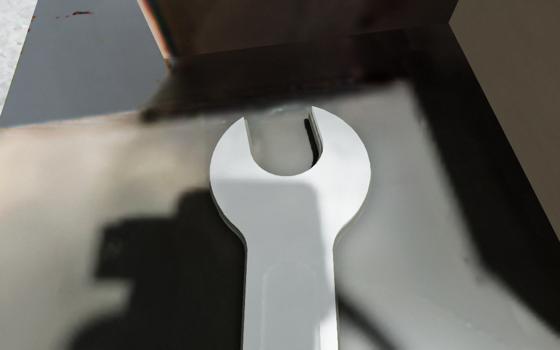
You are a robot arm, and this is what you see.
distance camera to the silver wrench @ (x=301, y=279): 90 mm
point (x=258, y=298) distance from viewpoint: 89 mm
dist the silver wrench @ (x=301, y=279) to point (x=289, y=343): 16 mm
point (x=270, y=214) depth estimate: 101 mm
point (x=552, y=69) depth: 100 mm
distance point (x=319, y=161) to point (x=258, y=298): 45 mm
viewer distance to point (x=289, y=343): 83 mm
point (x=323, y=248) camera range: 95 mm
